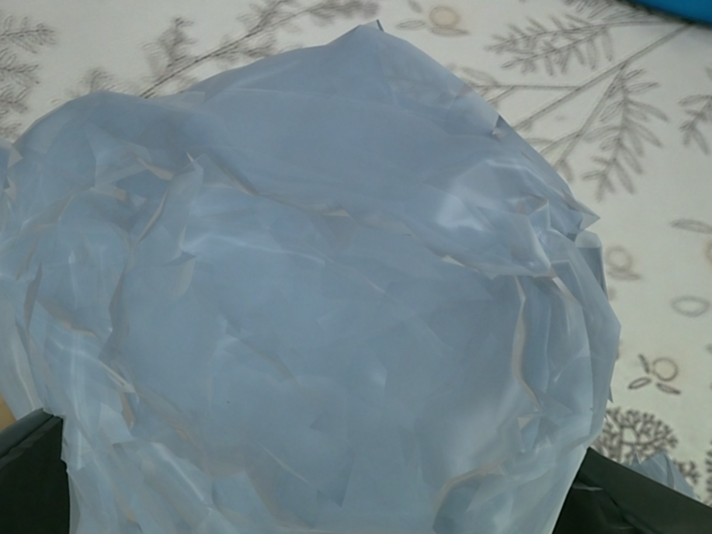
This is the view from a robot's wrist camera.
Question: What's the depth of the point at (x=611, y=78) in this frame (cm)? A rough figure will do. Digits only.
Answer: 22

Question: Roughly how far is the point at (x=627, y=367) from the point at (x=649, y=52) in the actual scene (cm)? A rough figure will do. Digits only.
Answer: 9

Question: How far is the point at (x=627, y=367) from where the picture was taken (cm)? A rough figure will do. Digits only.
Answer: 18

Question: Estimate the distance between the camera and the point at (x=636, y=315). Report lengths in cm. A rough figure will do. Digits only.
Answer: 19

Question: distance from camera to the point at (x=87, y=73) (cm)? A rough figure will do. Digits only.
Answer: 21

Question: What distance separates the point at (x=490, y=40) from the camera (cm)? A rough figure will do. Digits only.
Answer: 22

